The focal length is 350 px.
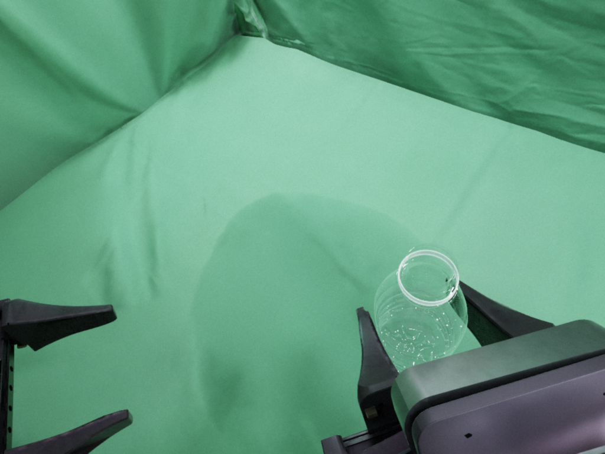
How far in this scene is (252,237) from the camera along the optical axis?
0.50 meters

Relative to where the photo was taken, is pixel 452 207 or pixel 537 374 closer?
pixel 537 374

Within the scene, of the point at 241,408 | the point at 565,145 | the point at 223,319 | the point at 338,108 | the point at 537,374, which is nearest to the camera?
the point at 537,374

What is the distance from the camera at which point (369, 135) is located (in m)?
0.56

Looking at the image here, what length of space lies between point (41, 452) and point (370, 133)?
0.52 m

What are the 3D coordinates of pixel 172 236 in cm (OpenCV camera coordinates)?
(-19.5, 1.4, 52.5)

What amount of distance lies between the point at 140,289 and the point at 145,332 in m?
0.06

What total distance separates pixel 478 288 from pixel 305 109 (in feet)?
1.32

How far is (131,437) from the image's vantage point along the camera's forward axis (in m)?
0.39

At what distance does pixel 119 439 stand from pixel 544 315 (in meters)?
0.48

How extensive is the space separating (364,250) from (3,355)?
0.37 metres

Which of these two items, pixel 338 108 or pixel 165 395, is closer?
pixel 165 395

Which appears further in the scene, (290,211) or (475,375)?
(290,211)

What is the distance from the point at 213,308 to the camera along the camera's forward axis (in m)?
0.45

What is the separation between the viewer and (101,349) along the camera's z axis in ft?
1.48

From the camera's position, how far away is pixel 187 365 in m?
0.42

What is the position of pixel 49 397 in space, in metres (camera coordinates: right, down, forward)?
(-0.311, 0.210, 0.431)

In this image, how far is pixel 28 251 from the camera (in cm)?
56.5

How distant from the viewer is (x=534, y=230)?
42.4cm

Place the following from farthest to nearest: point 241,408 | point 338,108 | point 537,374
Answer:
point 338,108 → point 241,408 → point 537,374

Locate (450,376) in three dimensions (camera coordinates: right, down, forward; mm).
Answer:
(49, 49, 115)

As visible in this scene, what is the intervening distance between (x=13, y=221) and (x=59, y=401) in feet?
1.16

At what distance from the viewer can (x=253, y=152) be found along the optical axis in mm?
585
